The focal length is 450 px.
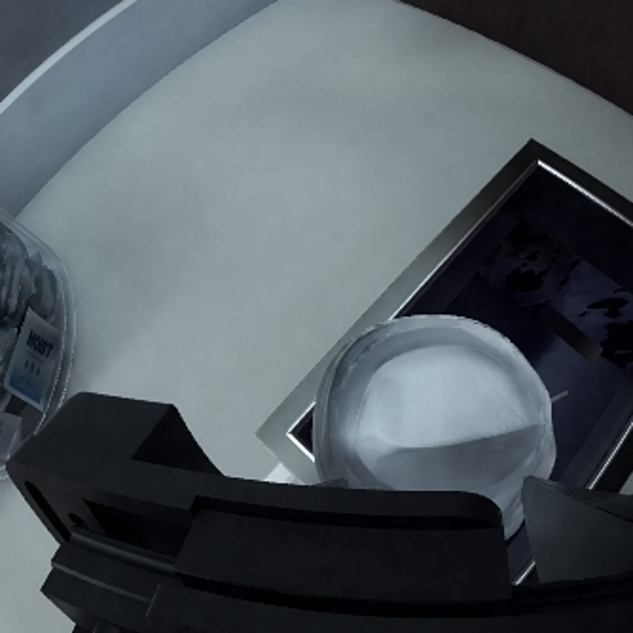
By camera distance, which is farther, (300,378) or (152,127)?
(152,127)

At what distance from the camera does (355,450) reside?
14.4 centimetres

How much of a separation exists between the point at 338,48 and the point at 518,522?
0.412 metres

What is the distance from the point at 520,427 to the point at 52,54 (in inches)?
18.81

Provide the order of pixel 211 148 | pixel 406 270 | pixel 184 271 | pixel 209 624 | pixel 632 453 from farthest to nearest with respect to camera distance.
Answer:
pixel 211 148, pixel 184 271, pixel 406 270, pixel 632 453, pixel 209 624

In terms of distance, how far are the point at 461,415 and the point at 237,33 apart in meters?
0.472

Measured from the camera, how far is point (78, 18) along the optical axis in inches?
13.00

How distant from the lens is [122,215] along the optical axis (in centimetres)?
36.4

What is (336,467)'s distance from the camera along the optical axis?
145mm

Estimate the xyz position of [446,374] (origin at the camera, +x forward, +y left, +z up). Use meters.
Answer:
(0.144, -0.042, -0.019)

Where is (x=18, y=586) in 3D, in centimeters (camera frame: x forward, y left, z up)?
(27.4, 25.7, -21.5)

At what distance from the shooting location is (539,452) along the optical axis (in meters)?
0.135

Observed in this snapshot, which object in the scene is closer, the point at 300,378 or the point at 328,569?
the point at 328,569

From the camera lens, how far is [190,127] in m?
0.384

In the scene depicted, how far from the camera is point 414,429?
13.8 centimetres

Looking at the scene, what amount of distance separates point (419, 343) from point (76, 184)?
39.7cm

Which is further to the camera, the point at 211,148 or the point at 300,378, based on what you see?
the point at 211,148

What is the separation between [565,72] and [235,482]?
40.6 cm

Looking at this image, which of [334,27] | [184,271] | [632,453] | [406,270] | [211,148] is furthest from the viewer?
[334,27]

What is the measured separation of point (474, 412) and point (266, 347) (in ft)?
0.564

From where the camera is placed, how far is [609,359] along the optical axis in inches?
21.13

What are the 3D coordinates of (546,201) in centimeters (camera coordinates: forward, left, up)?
(30.9, -17.5, 8.9)

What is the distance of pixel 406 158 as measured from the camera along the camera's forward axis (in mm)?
313
